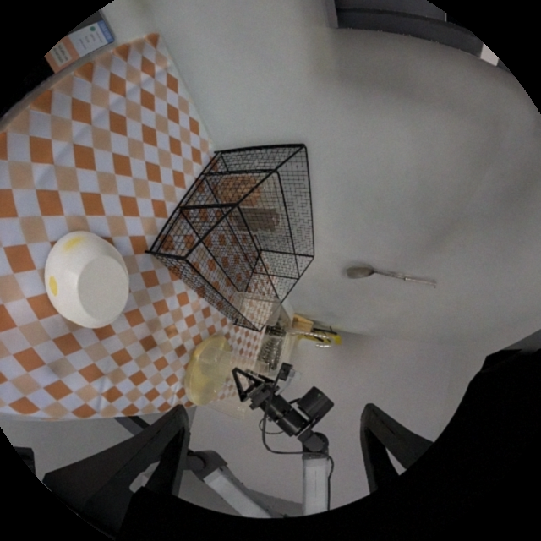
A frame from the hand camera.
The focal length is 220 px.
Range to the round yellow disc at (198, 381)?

482 mm.

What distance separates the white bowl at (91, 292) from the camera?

I'd estimate 174 mm.

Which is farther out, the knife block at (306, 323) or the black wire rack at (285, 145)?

My answer is the knife block.

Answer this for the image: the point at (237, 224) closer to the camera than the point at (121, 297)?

no

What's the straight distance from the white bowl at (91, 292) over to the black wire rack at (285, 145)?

~412 mm

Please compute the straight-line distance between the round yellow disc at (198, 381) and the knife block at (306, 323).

~1334 mm

